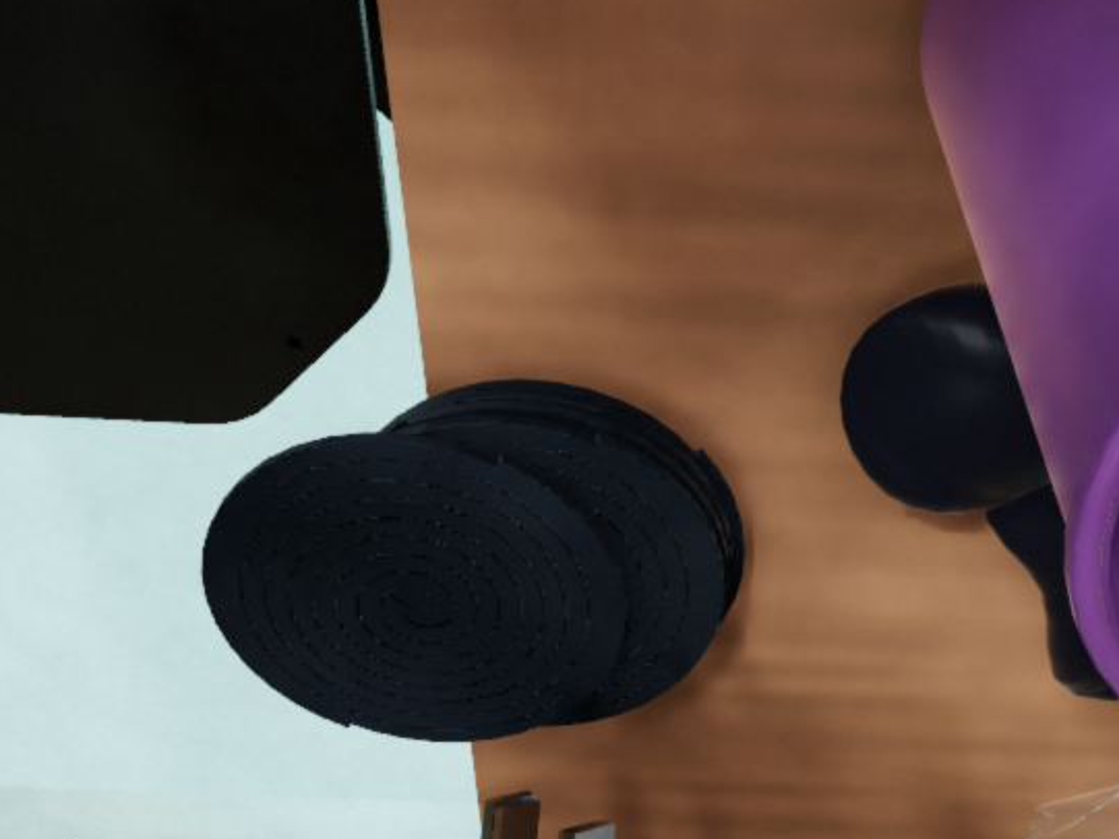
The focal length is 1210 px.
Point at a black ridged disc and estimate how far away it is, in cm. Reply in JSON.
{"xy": [420, 571], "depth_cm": 33.6}
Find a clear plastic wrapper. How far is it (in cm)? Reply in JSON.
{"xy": [1062, 825], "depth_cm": 43.2}
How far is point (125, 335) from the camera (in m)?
0.805
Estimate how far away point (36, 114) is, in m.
0.709
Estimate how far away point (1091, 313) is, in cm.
14.4
